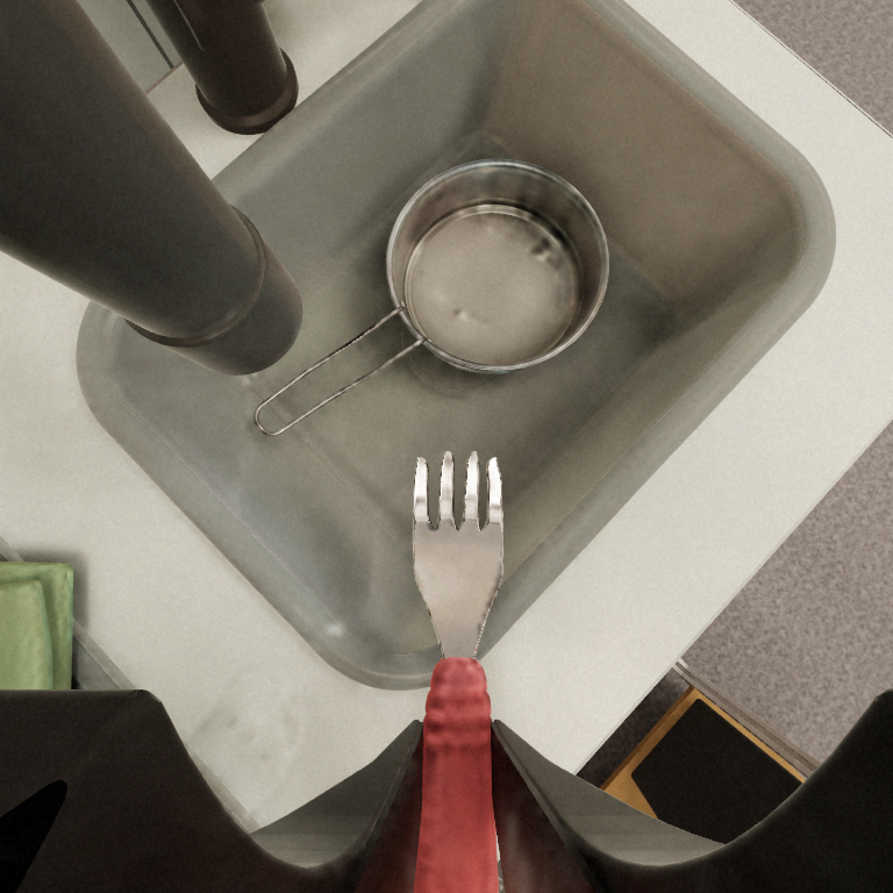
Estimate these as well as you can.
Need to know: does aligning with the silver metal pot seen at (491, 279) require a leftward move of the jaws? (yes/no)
no

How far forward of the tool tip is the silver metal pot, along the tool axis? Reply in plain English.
156 mm forward.

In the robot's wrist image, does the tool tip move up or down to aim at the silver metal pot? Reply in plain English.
That's a move up.

